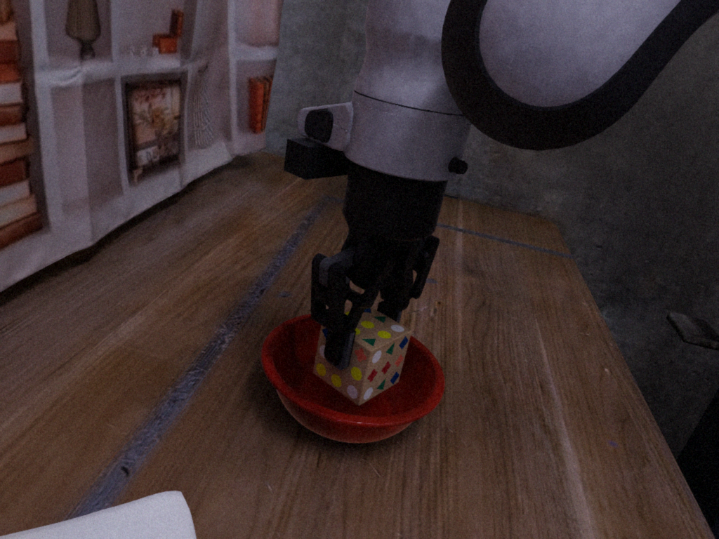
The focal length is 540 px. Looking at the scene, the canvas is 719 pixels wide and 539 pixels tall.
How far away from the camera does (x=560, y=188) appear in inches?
47.11

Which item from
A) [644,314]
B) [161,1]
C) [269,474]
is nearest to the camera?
[269,474]

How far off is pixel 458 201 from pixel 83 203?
82.0cm

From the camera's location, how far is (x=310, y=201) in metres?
1.020

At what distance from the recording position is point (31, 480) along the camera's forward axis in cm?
37.1

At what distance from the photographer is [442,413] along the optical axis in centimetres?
52.5

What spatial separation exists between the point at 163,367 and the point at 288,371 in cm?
11.7

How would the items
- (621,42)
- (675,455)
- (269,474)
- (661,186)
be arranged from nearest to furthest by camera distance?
(621,42) → (269,474) → (661,186) → (675,455)

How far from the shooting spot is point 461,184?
1.234 m

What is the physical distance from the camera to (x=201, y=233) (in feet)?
2.605

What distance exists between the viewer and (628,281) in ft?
4.079

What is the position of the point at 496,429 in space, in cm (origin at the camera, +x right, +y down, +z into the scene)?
(13.1, 15.4, 51.9)

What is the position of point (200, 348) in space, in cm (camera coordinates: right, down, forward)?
(-16.0, 7.9, 54.3)

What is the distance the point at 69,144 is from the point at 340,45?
74.8 centimetres

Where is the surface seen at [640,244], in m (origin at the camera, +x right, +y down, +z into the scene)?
(0.629, -0.056, 1.209)

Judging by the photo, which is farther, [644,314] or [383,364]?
[644,314]

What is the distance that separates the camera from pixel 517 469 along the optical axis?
475 mm

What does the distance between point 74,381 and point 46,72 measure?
29.7cm

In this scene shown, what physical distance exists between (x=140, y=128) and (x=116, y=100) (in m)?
0.074

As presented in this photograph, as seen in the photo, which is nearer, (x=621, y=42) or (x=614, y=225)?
(x=621, y=42)

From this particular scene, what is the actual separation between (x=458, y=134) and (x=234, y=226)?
1.779ft

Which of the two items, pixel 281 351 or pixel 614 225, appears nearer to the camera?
pixel 281 351

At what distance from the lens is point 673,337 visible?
4.175 ft
